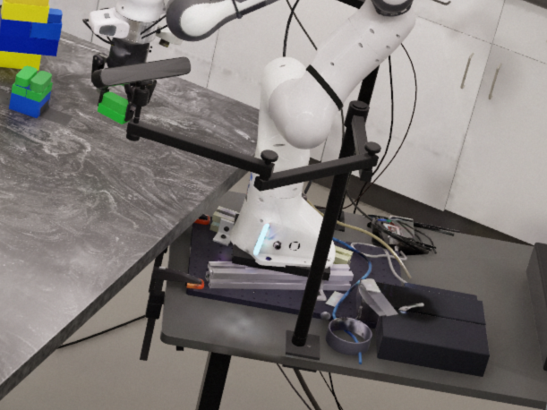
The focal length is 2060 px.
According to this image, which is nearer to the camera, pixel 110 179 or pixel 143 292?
pixel 110 179

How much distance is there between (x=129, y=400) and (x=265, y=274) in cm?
100.6

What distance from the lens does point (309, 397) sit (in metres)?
4.82

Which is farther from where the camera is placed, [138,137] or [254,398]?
[254,398]

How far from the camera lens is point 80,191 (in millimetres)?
3995

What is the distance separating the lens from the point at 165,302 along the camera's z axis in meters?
4.14

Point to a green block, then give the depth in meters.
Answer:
(110, 101), 4.069 meters

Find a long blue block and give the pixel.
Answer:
[5, 45]

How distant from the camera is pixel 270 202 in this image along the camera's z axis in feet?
13.70

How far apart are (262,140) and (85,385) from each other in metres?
1.20

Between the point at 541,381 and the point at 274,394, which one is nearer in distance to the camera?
the point at 541,381

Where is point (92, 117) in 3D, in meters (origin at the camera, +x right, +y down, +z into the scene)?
(-0.374, -0.181, 4.253)

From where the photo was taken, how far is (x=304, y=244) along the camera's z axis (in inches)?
166.28

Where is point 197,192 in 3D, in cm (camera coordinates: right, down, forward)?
(-15.1, -2.6, 408.3)

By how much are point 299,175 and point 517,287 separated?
108.3cm

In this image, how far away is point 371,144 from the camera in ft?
11.90

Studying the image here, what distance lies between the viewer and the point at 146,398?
16.763 ft

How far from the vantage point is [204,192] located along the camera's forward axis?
4.09m

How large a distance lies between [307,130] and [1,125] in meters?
0.63
